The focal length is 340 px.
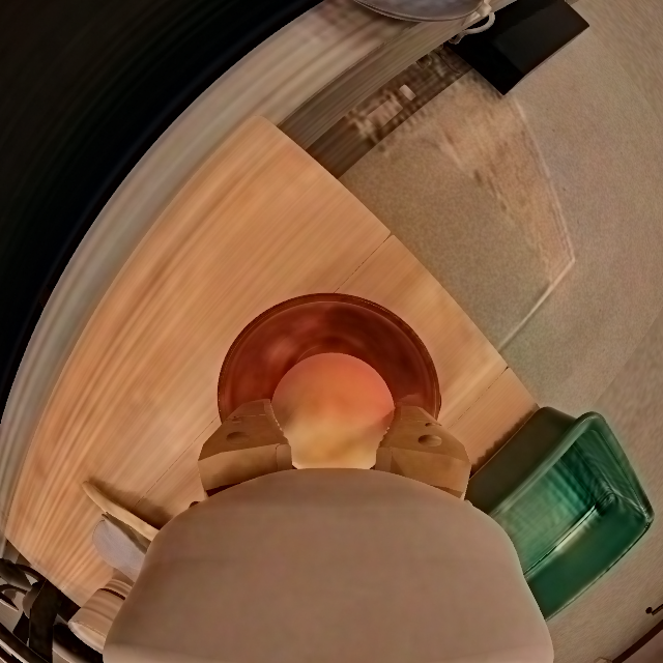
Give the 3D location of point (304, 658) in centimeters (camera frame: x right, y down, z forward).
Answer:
(-0.4, 4.2, 2.9)

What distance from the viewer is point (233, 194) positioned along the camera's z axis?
241 mm

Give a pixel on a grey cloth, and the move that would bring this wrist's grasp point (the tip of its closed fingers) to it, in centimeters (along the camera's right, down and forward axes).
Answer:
(106,546), offset (-28.6, 22.2, 9.9)

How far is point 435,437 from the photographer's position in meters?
0.12

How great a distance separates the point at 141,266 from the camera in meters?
0.25

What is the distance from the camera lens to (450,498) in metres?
0.07

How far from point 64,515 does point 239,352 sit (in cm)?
39.3

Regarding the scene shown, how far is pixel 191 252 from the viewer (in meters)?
0.25

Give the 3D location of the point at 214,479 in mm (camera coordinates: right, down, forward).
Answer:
(-39, 49, 101)

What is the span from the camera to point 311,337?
0.25 metres

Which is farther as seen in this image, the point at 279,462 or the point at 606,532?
the point at 606,532

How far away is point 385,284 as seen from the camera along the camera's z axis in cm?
25.3

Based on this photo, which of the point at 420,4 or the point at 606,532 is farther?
the point at 606,532

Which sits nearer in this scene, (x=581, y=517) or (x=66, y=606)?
(x=581, y=517)

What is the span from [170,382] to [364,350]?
0.17 m

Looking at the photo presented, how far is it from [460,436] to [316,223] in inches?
8.58

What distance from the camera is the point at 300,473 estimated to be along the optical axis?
8.2cm

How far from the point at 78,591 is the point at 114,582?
0.17m
